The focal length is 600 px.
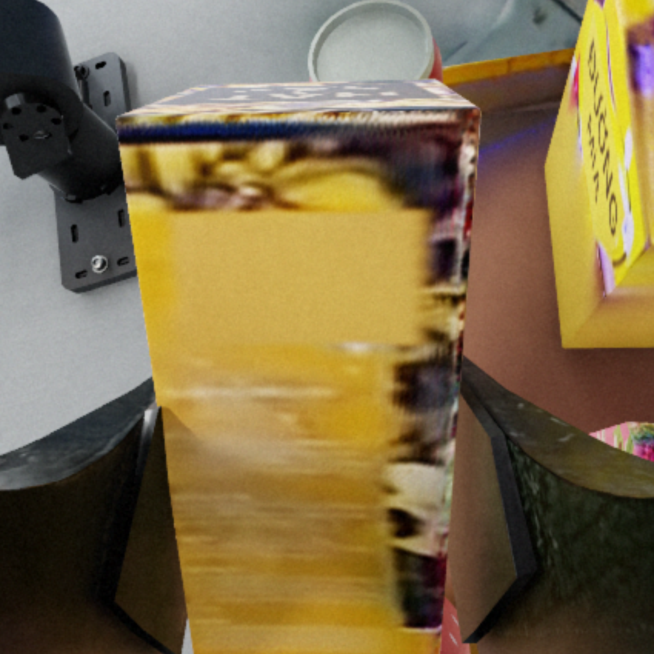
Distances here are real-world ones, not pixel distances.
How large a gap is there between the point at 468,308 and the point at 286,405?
26.1 centimetres

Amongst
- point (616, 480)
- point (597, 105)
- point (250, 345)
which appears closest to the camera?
point (616, 480)

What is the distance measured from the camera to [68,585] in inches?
2.85

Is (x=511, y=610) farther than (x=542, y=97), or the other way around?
(x=542, y=97)

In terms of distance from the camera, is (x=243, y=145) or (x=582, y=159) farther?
(x=582, y=159)

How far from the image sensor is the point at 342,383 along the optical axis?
0.095 metres

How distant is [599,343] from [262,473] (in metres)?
0.257

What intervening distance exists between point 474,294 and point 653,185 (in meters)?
0.172

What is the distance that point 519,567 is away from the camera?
0.273 feet

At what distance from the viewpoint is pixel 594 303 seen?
243 millimetres

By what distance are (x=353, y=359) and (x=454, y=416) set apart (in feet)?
0.064

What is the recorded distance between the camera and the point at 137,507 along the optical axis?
8.9 cm

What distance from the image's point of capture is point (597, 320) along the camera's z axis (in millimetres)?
261

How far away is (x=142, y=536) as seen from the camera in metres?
0.092

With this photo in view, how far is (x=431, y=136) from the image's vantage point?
0.258 feet

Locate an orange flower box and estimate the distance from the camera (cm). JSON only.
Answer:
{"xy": [279, 270], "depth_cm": 8.7}

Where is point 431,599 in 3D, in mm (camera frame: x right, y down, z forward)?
(19, 51, 115)

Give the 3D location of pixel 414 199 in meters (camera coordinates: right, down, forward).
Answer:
(0.012, -0.018, 0.082)
